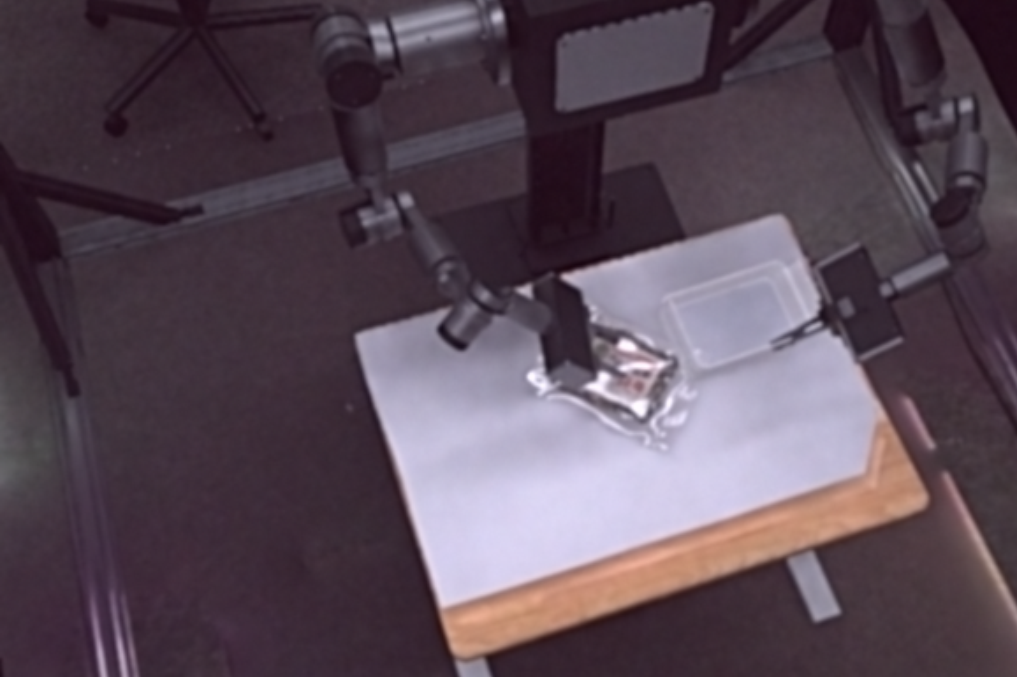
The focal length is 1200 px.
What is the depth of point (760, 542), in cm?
188.3
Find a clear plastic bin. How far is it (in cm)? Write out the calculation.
Position in the image: (708, 315)
Edge pixels: (670, 342), (816, 292)
Span in pixels = √((816 − 670)² + (342 − 292)²) = 154 px
Actual span ≈ 24.0 cm
Depth = focal length × actual span / span in pixels = 1200 × 24.0 / 154 = 187.0 cm
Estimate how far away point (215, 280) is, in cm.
280.3
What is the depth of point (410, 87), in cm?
304.4
